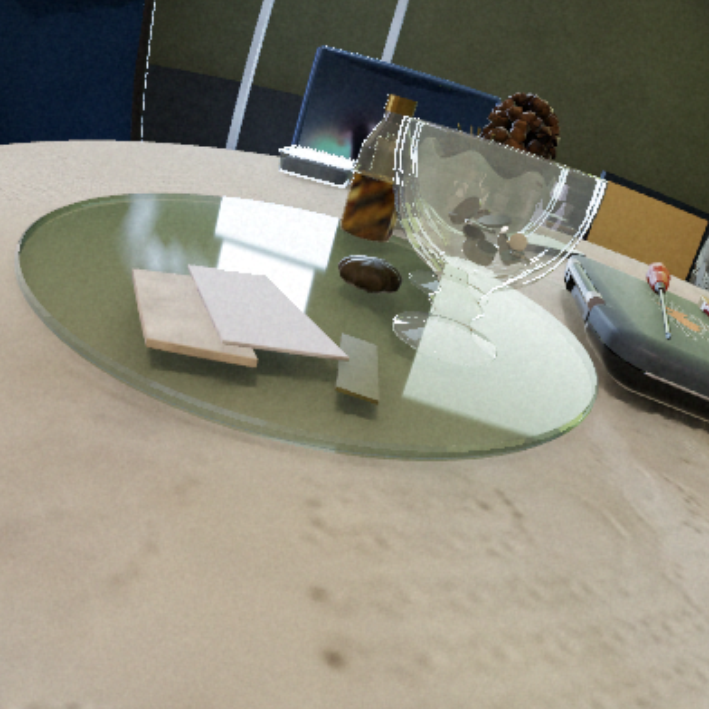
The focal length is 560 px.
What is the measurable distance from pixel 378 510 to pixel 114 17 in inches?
32.67

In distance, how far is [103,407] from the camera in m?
0.168

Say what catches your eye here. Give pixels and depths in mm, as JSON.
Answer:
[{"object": "glass goblet", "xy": [451, 187], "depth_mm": 207}, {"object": "thin flat rectangular strip", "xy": [353, 371], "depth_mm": 214}, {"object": "dark case", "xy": [690, 360], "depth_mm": 263}, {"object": "plastic box", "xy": [310, 160], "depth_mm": 681}]

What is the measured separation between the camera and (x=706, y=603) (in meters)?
0.146

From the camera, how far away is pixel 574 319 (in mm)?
412

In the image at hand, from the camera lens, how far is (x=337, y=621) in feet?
0.394

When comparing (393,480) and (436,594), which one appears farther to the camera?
(393,480)

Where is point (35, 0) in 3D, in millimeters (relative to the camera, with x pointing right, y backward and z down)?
(-429, -555, -452)

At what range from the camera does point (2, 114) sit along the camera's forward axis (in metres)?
0.576

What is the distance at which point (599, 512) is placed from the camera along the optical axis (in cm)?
18.4

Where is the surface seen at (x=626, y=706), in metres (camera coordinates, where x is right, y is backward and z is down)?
(0.064, -0.108, 0.087)

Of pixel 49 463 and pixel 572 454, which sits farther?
pixel 572 454

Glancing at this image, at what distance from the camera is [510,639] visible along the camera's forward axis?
12.5 centimetres

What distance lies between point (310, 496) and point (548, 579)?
0.239ft

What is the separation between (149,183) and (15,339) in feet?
1.032

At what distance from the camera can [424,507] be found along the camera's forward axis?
0.547ft

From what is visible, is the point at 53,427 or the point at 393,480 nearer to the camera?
the point at 53,427

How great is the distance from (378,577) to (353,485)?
0.037 m
